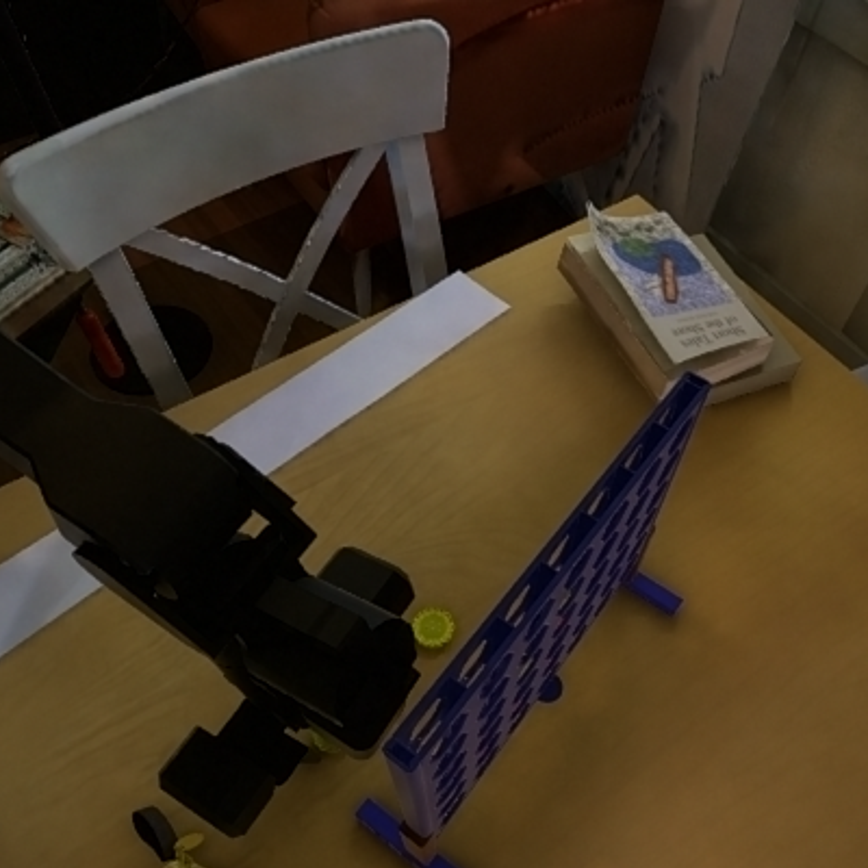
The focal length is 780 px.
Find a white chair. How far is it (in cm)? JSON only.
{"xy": [135, 179], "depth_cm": 69.0}
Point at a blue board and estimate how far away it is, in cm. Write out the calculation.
Location: (647, 480)
Edges: (408, 861), (692, 435)
Apparent span = √((692 − 408)² + (861 − 435)²) = 512 px
Physical span ≈ 30.8 cm
Distance from the camera = focal length × physical span ÷ apparent span = 780 × 30.8 ÷ 512 = 46.9 cm
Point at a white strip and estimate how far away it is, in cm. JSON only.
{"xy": [33, 582], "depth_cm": 61.7}
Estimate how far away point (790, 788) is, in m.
0.55
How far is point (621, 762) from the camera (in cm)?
55.9
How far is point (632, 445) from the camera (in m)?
0.40
